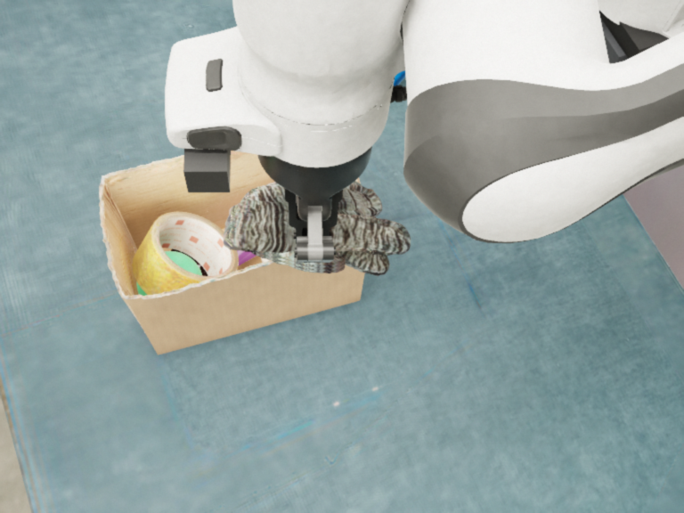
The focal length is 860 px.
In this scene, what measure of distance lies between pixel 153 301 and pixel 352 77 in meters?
0.39

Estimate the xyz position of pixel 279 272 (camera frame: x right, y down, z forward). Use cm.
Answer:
(-5.8, 1.5, 79.1)

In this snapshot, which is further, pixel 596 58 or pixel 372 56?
pixel 372 56

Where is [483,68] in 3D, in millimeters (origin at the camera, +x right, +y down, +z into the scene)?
(60, -80, 365)

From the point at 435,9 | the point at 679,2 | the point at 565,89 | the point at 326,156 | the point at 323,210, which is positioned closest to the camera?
the point at 565,89

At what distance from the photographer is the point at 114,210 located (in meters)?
0.82

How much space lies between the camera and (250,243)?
2.107ft

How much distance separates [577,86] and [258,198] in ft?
1.14

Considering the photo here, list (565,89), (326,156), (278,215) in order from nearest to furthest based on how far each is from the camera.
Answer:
(565,89)
(326,156)
(278,215)

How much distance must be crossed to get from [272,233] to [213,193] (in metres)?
0.25

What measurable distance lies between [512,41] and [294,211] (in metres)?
0.26

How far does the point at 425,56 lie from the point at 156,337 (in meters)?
0.53

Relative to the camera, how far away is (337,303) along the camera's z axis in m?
0.91

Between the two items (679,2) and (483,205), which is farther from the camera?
(679,2)

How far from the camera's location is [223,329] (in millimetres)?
876

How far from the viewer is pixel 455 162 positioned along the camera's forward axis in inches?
14.37

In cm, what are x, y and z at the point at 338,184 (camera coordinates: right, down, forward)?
(-0.2, -4.5, 53.9)

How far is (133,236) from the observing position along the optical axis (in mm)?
895

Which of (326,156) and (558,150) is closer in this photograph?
(558,150)

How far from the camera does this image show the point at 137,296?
0.75m

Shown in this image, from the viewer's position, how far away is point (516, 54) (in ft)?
1.19

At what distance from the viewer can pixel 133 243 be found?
35.13 inches

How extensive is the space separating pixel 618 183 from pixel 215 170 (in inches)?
9.09
